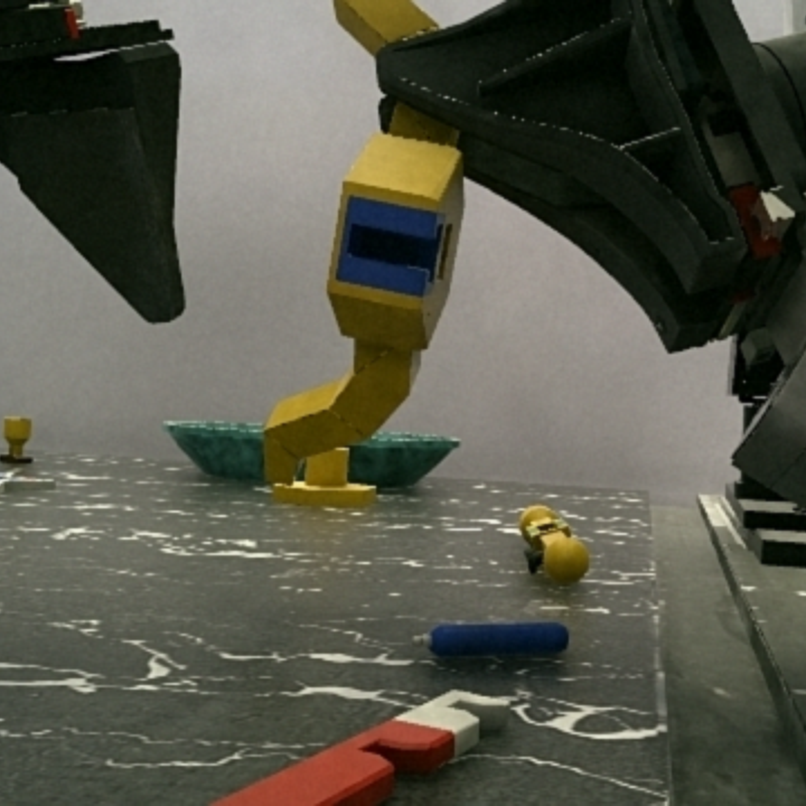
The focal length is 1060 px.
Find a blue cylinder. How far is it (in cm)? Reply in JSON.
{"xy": [536, 632], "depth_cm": 30.4}
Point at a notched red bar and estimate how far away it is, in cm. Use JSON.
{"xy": [426, 742], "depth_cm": 20.5}
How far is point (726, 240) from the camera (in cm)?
27.5
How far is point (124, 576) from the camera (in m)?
0.39
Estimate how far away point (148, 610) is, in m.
0.34
